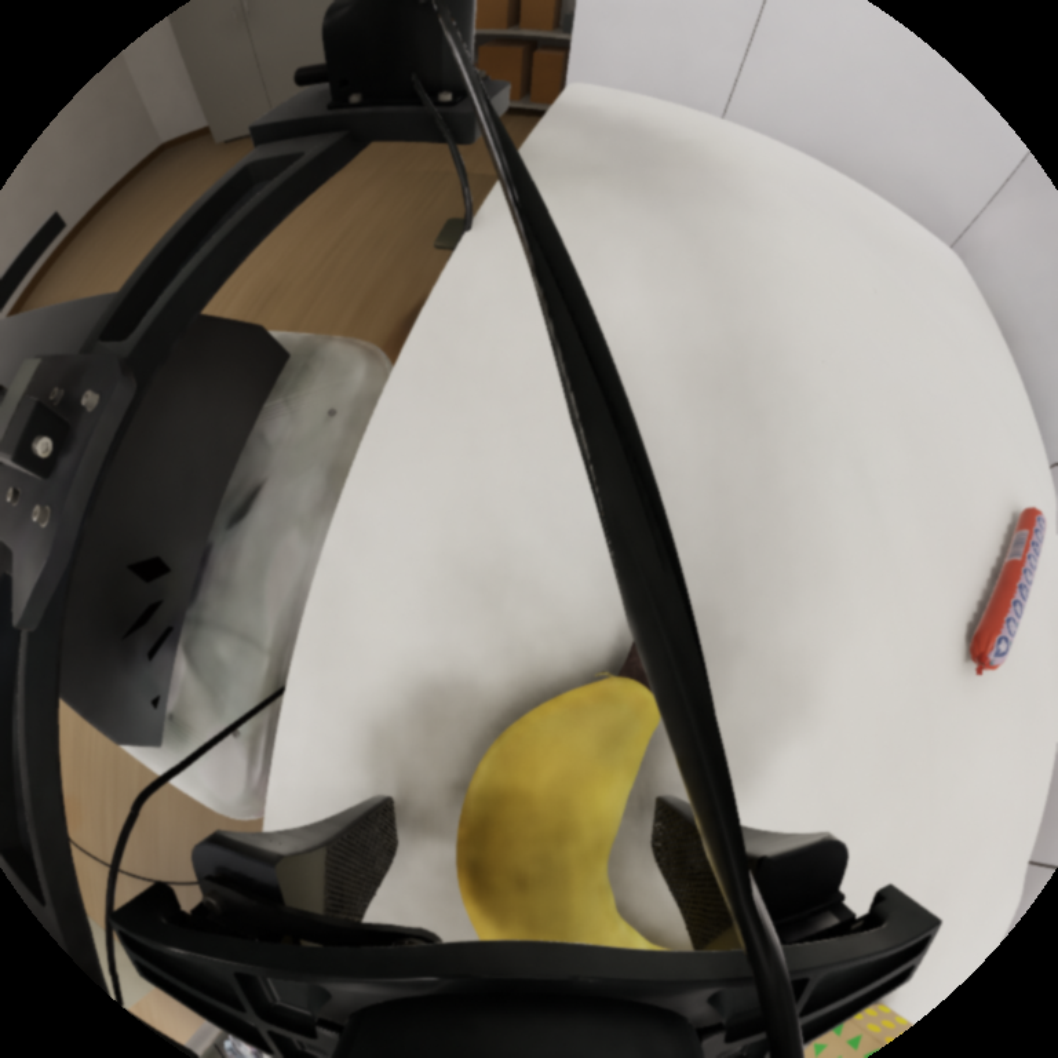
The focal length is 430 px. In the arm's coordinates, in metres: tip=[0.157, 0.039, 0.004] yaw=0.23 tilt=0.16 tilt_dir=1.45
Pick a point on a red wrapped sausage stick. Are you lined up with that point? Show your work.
Red wrapped sausage stick: at (1000, 613)
Going straight down, the gripper lands at: (523, 820)
Gap right in the picture ≈ 0.273 m
Gap up in the picture ≈ 0.054 m
Picture right, in the arm's axes = (cos(yaw), sin(yaw)) = (cos(0.23), sin(0.23)) = (0.974, 0.228)
Picture up, in the arm's axes = (-sin(yaw), cos(yaw)) = (-0.228, 0.974)
Move = gap right × picture right + gap up × picture up = 0.273 × (0.974, 0.228) + 0.054 × (-0.228, 0.974) = (0.254, 0.115) m
Goal = tip + move = (0.157, 0.039) + (0.254, 0.115) = (0.411, 0.154) m
Length of the move = √(0.254² + 0.115²) = 0.279 m
Lined up (within 0.02 m)? 0.279 ≥ 0.02, so no
